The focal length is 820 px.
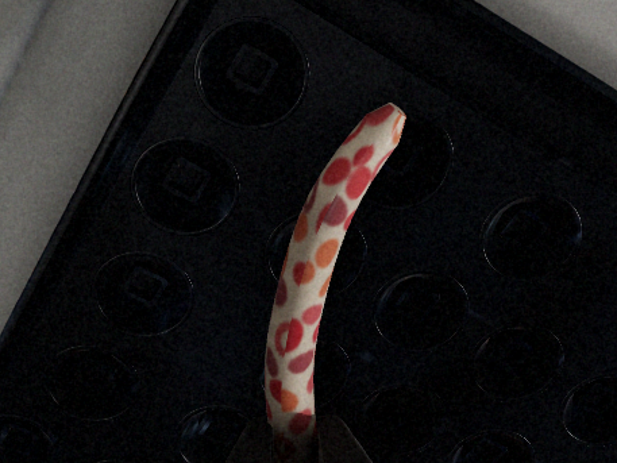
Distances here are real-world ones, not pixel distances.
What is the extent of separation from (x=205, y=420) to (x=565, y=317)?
0.061 meters

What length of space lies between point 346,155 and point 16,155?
0.058 m

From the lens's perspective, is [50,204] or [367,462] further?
[50,204]

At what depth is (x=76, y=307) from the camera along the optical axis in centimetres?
12.4

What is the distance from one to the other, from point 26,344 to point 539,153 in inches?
3.23

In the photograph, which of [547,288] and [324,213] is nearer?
[324,213]

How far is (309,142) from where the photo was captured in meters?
0.114

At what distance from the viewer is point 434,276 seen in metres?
0.126

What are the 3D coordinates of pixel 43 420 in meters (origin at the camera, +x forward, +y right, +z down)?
(0.133, -0.043, 0.031)

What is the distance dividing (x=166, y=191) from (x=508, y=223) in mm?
51

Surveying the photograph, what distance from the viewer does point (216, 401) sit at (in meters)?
0.133

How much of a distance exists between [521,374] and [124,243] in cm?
6.8

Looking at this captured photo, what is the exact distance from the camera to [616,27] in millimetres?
119

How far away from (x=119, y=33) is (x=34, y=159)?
24mm

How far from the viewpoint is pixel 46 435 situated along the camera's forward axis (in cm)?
13.7

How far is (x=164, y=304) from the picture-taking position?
128 mm

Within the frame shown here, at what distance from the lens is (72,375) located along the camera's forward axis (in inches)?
5.28

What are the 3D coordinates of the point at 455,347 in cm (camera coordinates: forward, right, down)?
(13.1, 2.3, 1.8)

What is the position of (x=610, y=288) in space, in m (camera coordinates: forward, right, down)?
(0.127, 0.047, 0.009)

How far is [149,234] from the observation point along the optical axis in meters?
0.119

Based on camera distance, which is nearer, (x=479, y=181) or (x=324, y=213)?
(x=324, y=213)
